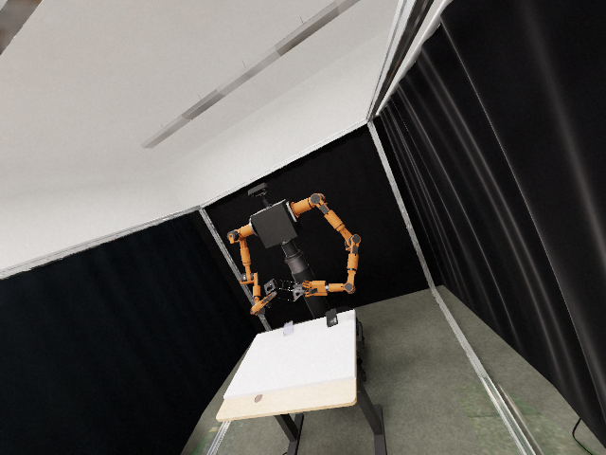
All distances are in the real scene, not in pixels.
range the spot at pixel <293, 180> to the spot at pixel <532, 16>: 6.8 ft.
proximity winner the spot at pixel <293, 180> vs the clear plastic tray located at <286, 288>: The clear plastic tray located at <286, 288>.
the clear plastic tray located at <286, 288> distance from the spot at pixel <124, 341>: 4.8 ft.
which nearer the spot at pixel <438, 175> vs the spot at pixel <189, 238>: The spot at pixel <438, 175>.
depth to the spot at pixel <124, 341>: 5.9 ft.
